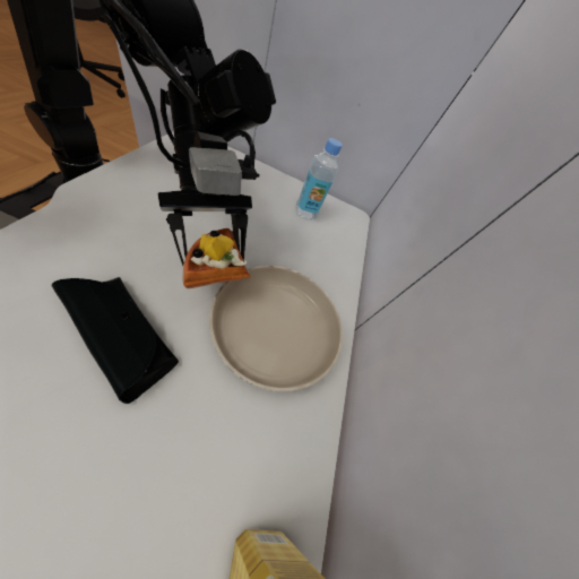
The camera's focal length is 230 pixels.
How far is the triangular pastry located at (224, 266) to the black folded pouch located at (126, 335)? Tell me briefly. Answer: Somewhere around 144 millimetres.
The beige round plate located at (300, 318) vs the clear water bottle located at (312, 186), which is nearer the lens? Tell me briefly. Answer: The beige round plate, I think.
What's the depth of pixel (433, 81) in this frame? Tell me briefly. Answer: Its depth is about 448 millimetres.
